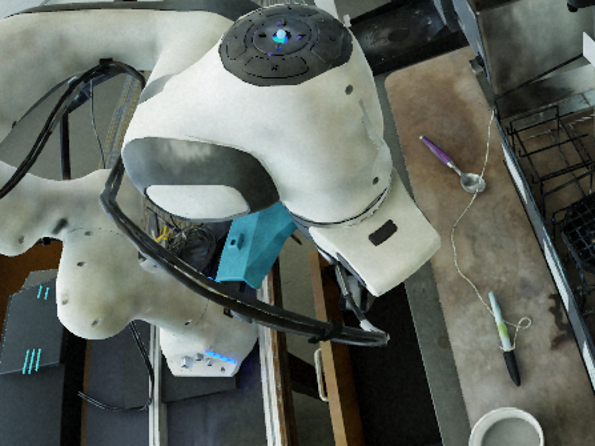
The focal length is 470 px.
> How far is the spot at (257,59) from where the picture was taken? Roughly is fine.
0.23 m
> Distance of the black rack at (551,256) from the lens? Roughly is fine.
0.53 m
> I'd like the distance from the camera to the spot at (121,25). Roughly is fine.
0.33 m
